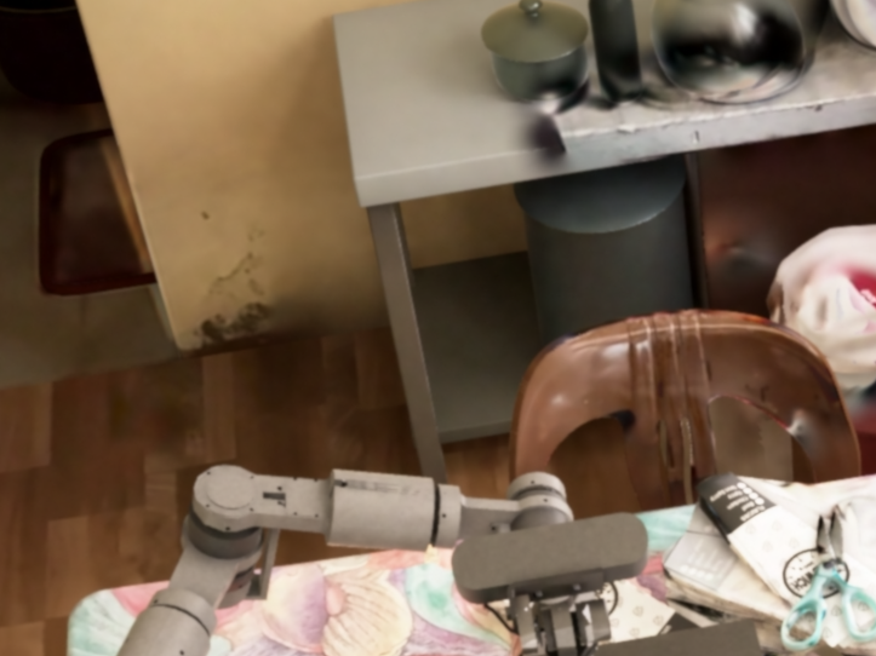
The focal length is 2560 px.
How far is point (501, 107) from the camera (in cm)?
395.5
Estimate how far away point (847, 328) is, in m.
3.909
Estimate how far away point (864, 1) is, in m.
3.876
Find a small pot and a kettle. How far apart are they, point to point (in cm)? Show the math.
Small pot: pixel (537, 70), depth ~ 389.8 cm
Kettle: pixel (702, 21), depth ~ 383.6 cm
Difference in the image plane ~ 25.7 cm
Depth difference = 389.8 - 383.6 = 6.2 cm
Total distance = sqrt(difference in the image plane**2 + depth difference**2) = sqrt(25.7**2 + 6.2**2) = 26.4 cm
